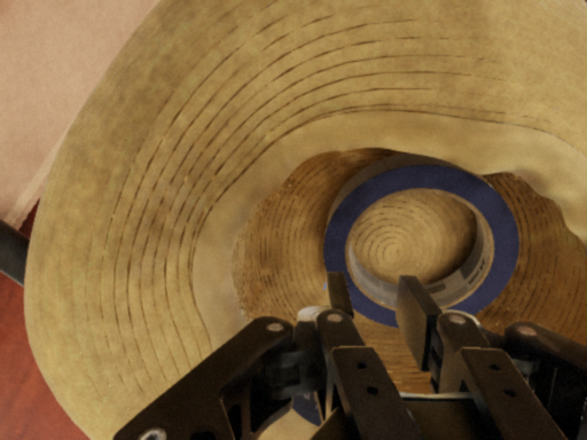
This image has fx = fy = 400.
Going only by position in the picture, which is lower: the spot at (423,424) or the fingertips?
the spot at (423,424)
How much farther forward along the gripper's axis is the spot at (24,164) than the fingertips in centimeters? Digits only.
10.8
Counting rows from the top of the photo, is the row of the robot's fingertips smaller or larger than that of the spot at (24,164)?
larger
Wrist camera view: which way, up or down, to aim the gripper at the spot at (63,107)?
up
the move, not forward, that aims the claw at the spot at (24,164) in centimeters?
left 20.9 / up 4.2
